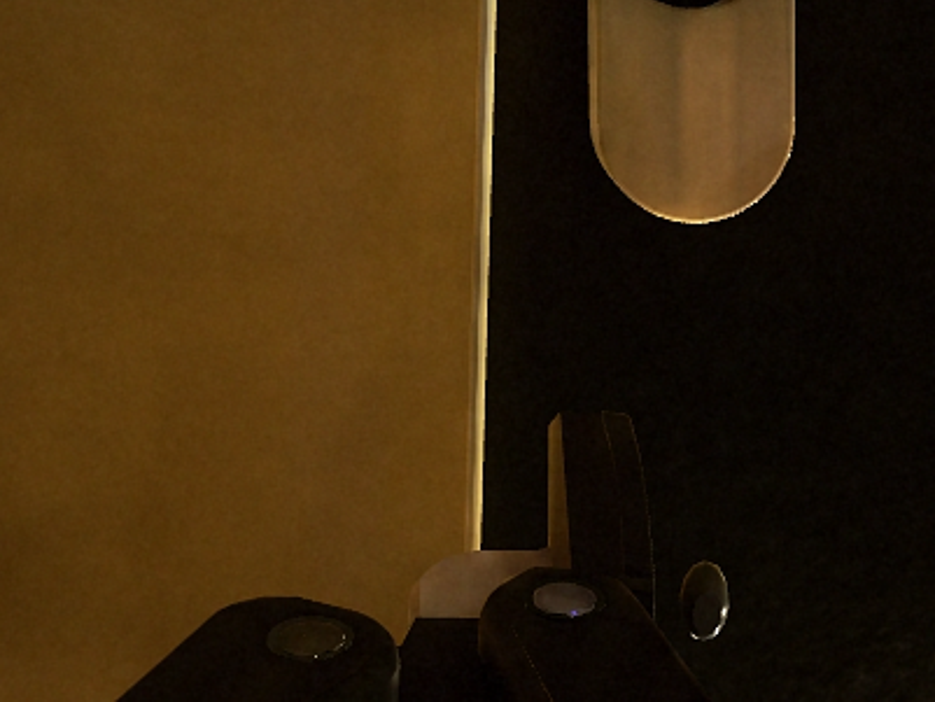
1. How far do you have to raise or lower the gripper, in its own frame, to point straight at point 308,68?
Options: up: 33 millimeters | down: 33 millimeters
up: 33 millimeters
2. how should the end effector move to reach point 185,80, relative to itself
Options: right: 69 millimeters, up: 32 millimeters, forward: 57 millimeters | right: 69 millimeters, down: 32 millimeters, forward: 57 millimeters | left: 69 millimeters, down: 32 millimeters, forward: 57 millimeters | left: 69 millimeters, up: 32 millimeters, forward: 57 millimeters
left: 69 millimeters, up: 32 millimeters, forward: 57 millimeters
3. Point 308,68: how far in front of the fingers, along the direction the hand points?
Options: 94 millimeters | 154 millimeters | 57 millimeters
57 millimeters
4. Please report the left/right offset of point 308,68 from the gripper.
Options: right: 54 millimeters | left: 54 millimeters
left: 54 millimeters
